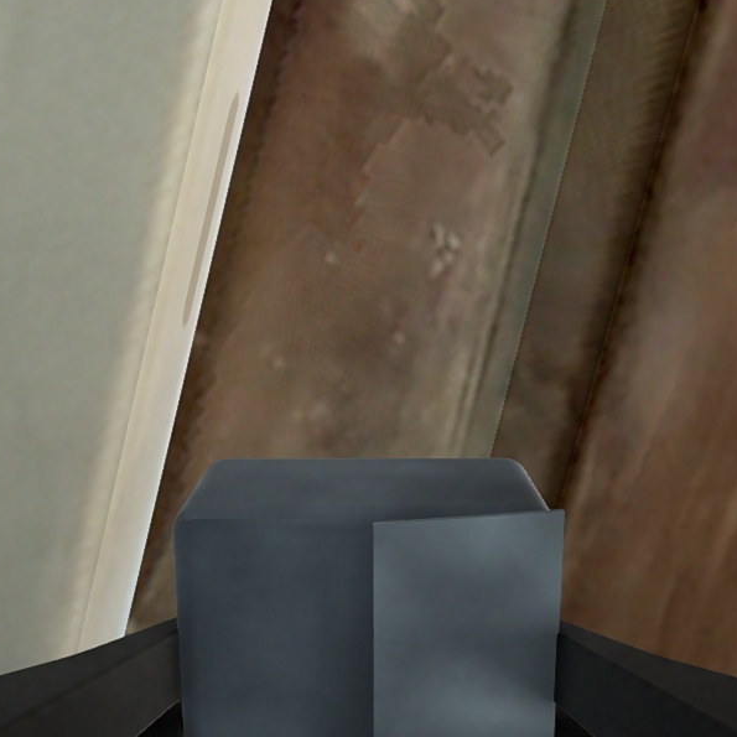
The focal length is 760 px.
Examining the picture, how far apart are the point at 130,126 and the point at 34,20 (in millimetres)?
24

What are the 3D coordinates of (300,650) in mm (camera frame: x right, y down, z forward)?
(-9, 38, 102)

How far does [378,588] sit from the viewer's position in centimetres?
9.6

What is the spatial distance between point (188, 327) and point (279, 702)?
0.113 m

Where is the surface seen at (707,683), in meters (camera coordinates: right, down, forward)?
(0.032, 0.030, 0.073)

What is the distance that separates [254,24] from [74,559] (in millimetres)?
125

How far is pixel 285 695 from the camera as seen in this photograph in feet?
0.339

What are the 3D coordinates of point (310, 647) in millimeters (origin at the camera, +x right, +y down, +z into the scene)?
(-8, 37, 102)

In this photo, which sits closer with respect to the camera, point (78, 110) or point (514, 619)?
point (514, 619)

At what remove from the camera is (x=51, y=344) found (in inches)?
5.62

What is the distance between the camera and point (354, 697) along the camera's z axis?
0.339 feet

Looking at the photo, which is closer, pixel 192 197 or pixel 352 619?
pixel 352 619

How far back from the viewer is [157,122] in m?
0.136

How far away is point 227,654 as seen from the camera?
0.102 metres

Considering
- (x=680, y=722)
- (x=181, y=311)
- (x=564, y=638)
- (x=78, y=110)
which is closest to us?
(x=680, y=722)

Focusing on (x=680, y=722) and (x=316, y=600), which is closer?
(x=680, y=722)

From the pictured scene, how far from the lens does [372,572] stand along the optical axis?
0.100m

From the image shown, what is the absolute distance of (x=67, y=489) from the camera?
14.8 cm

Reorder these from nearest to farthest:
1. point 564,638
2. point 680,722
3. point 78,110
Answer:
point 680,722, point 564,638, point 78,110

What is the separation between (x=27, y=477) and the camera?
147 mm
